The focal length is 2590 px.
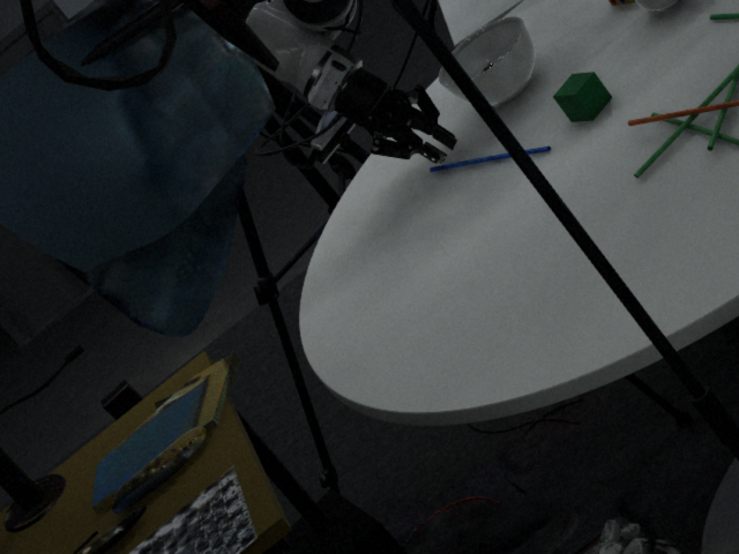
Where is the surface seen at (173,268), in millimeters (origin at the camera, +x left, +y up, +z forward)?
(202, 9, 2665)

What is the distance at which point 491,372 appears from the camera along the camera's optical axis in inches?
127.54

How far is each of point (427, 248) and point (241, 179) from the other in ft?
3.201

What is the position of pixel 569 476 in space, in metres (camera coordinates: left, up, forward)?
(-0.341, -0.339, 4.410)

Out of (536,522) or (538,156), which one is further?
(536,522)

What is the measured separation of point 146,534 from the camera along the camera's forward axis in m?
3.482

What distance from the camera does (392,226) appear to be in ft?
12.313

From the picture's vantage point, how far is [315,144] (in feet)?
12.427

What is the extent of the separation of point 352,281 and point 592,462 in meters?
0.869

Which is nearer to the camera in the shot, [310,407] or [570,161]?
[570,161]

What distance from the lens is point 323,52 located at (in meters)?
3.738

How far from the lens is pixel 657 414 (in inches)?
172.76

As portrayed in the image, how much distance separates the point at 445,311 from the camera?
344.5 centimetres

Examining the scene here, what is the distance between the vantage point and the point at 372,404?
132.62 inches

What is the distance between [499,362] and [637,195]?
1.002 feet

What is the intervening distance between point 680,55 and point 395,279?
1.654ft

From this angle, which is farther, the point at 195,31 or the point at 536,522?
the point at 536,522
